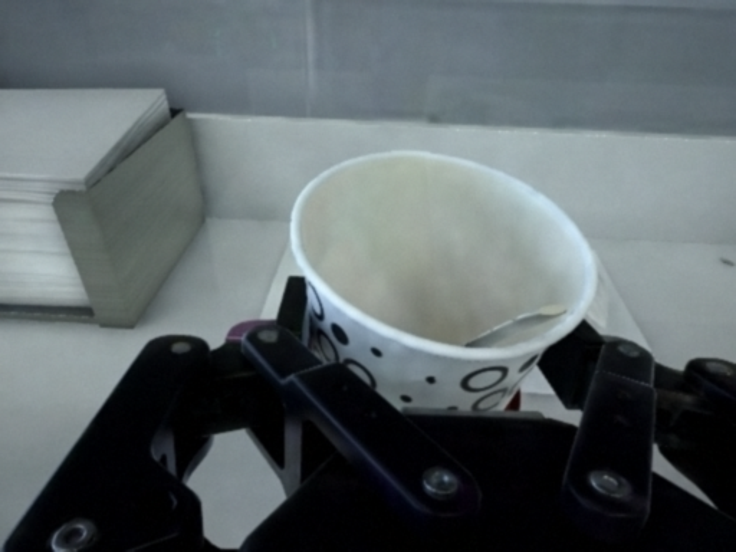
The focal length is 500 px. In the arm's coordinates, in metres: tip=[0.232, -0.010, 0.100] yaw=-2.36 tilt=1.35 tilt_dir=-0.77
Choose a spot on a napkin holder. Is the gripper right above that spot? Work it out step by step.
Napkin holder: at (135, 237)
Spot straight below the gripper: (408, 377)
Error right in the picture ≈ -0.176 m
Error up in the picture ≈ 0.176 m
Picture right, in the arm's axes = (cos(yaw), sin(yaw)) = (cos(-2.36), sin(-2.36)) = (-0.710, -0.704)
Picture up, in the arm's axes = (-sin(yaw), cos(yaw)) = (0.704, -0.710)
Move = error right × picture right + error up × picture up = -0.176 × (-0.710, -0.704) + 0.176 × (0.704, -0.710) = (0.249, -0.001) m
New position = tip + move = (0.232, -0.010) + (0.249, -0.001) = (0.481, -0.011) m
Distance to move = √(0.249² + (-0.001)²) = 0.249 m
Lined up (within 0.02 m)? 0.249 ≥ 0.02, so no
